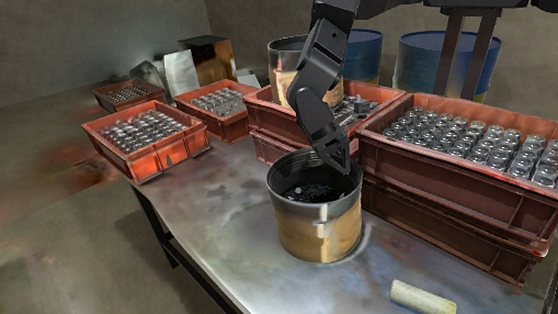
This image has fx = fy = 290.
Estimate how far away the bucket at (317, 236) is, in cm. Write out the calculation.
True size ≈ 20.0 cm
Edges: (271, 205), (360, 205)
Size in pixels = 360 - 271 = 89 px
Distance = focal length × true size / size in pixels = 290 × 20.0 / 89 = 65.2 cm
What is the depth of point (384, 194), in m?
0.73
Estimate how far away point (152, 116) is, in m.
1.21
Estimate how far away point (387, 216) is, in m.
0.76
